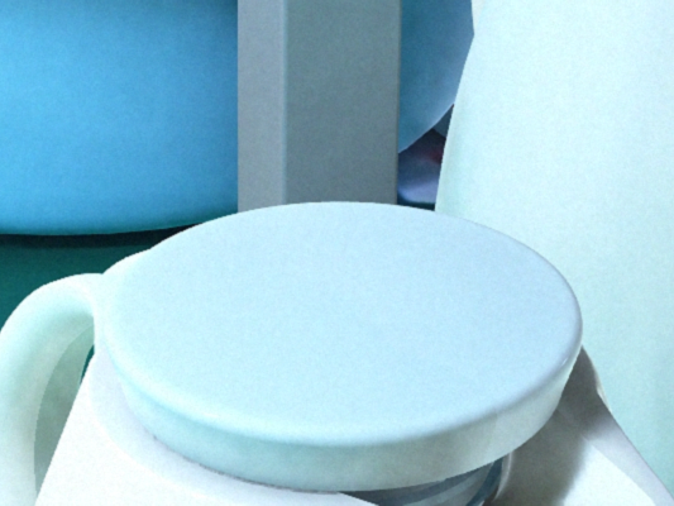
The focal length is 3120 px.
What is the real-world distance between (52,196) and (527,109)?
0.814ft

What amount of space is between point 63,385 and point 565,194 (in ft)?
0.569

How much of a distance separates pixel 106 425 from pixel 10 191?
45.2 cm

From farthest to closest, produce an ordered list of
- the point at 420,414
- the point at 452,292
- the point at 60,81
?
the point at 60,81 → the point at 452,292 → the point at 420,414

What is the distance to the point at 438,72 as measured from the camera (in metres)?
1.032

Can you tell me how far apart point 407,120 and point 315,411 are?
525 millimetres

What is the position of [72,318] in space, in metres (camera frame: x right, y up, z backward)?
(-0.051, -0.013, -0.605)

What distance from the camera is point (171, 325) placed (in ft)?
1.756

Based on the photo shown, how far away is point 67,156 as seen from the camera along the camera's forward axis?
0.970m

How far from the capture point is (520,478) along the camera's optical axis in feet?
1.777

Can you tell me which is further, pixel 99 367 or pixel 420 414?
pixel 99 367

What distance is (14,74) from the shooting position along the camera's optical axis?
3.113 ft

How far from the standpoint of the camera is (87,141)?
966 millimetres

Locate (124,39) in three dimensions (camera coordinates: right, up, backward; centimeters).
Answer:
(-6.4, 6.4, -94.2)

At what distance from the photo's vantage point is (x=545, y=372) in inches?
20.62

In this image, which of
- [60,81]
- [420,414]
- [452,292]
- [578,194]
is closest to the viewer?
[420,414]

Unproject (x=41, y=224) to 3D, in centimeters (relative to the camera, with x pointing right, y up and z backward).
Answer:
(-9.4, 0.9, -99.0)

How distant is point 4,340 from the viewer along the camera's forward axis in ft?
2.055

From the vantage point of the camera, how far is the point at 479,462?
1.708ft

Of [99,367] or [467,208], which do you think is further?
[467,208]

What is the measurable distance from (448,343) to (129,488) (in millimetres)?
59

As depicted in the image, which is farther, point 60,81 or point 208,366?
point 60,81

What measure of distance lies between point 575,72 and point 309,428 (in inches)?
10.71
